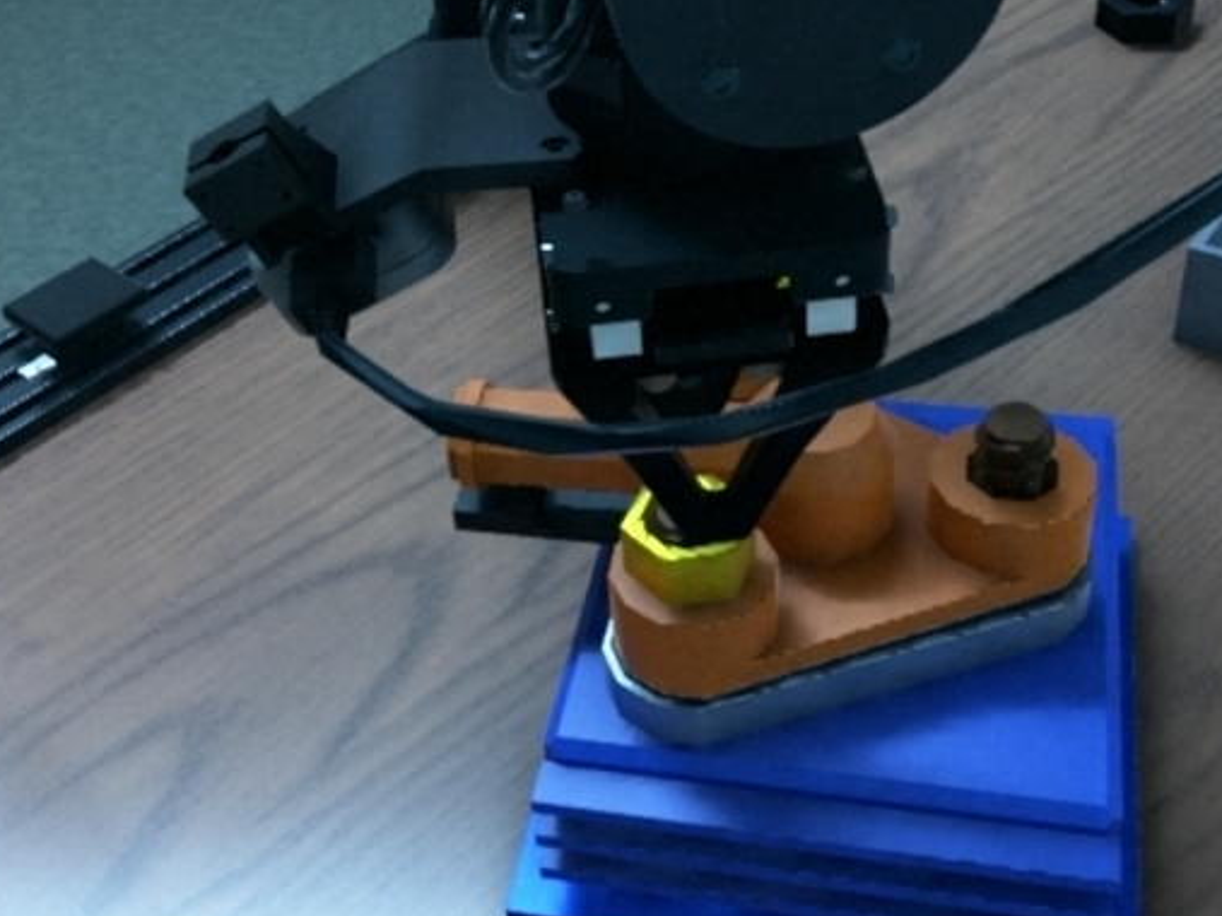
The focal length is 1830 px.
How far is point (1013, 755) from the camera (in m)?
0.462
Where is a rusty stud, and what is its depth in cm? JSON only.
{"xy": [1030, 439], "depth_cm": 46.1}
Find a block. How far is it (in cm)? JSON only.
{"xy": [972, 734], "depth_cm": 46.8}
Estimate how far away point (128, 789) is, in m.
0.560
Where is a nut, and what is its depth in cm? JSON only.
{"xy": [661, 572], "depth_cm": 44.7}
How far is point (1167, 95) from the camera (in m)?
0.803
